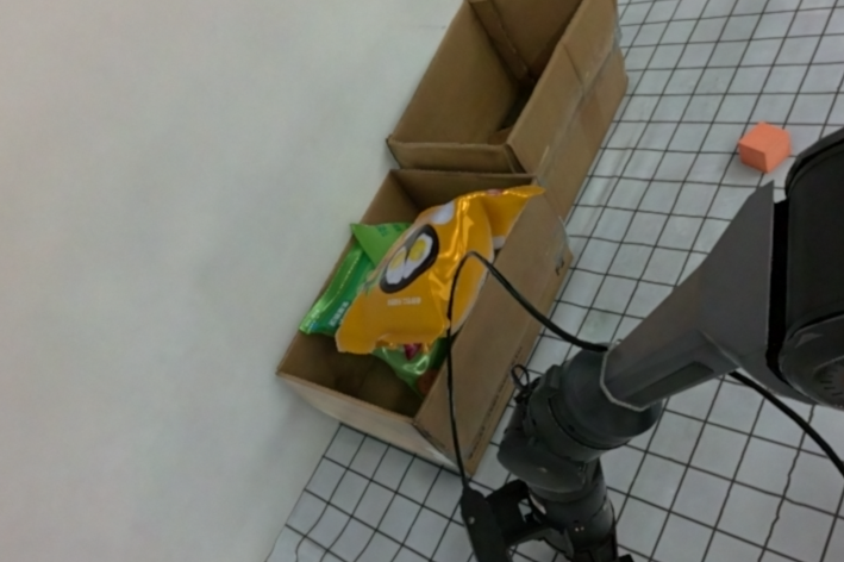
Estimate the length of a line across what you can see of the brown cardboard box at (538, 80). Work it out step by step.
True size ≈ 25.0 cm
Edges: (444, 36), (614, 117)
Size in pixels = √((614 − 444)² + (117 − 36)²) = 188 px
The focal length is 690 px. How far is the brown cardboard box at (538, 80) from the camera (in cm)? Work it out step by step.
Depth = focal length × true size ÷ size in pixels = 690 × 25.0 ÷ 188 = 91.8 cm
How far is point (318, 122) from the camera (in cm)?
78.1
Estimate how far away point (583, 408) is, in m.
0.379
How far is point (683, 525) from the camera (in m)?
0.624
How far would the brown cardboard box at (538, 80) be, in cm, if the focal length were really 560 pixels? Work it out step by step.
Depth = focal length × true size ÷ size in pixels = 560 × 25.0 ÷ 188 = 74.5 cm
